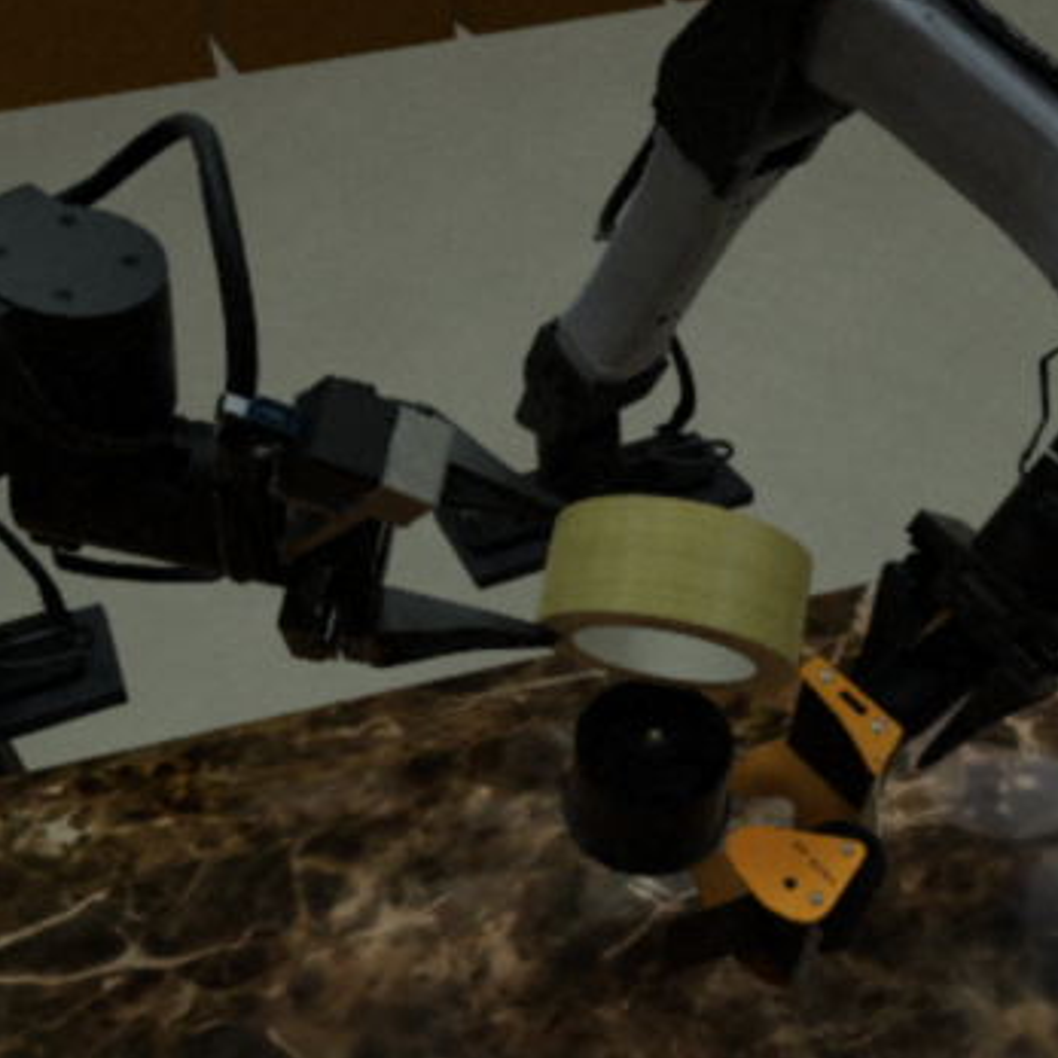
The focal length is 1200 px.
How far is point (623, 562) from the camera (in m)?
0.451
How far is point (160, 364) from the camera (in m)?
0.409
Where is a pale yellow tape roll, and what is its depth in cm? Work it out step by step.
Position in the image: (611, 596)
Edges: (545, 571), (804, 614)
Size in the image = √((804 - 545)² + (614 - 571)²) = 263 px
Physical size ≈ 10.4 cm
Depth = focal length · physical size / size in the image = 1200 · 10.4 / 263 = 47.5 cm
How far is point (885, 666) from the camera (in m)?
0.597
